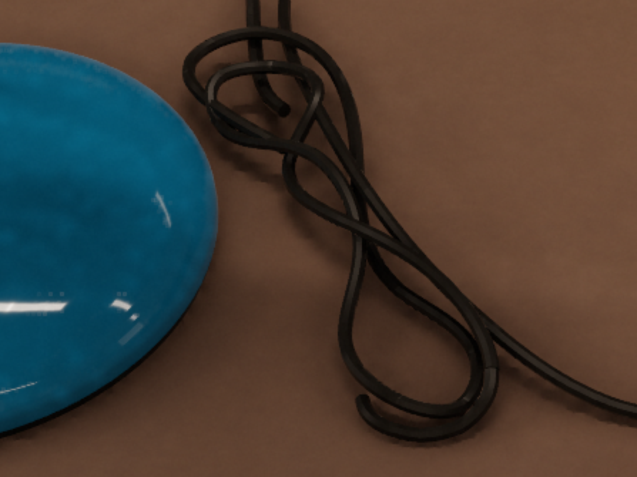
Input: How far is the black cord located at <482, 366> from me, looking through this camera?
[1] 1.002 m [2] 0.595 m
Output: [2] 0.595 m
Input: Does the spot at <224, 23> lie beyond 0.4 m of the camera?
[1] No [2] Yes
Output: [2] Yes
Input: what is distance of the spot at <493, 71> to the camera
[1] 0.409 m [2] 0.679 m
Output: [2] 0.679 m
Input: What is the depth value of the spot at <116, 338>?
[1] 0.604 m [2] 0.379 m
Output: [1] 0.604 m
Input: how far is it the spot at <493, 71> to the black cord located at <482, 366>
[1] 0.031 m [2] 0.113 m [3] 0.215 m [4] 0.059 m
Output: [2] 0.113 m
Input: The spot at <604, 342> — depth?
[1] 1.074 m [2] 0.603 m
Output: [2] 0.603 m
